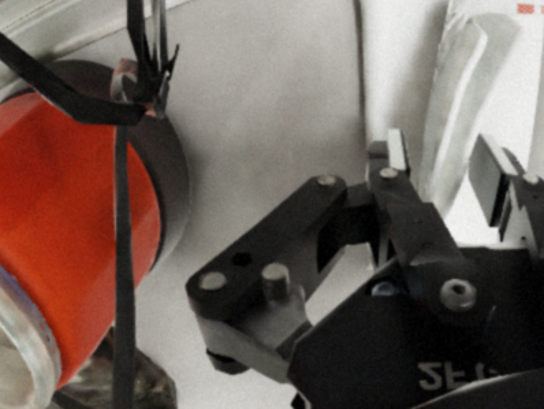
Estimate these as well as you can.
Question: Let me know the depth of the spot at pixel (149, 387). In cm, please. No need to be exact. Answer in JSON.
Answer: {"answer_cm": 25}

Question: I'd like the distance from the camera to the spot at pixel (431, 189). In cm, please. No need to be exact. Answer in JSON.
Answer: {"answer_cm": 15}

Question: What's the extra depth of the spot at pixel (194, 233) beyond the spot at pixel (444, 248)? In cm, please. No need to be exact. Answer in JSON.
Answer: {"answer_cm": 13}

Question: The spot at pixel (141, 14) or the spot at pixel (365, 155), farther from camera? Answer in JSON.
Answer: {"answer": "spot at pixel (365, 155)"}

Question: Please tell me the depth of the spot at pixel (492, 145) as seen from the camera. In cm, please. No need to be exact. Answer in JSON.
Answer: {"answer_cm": 14}

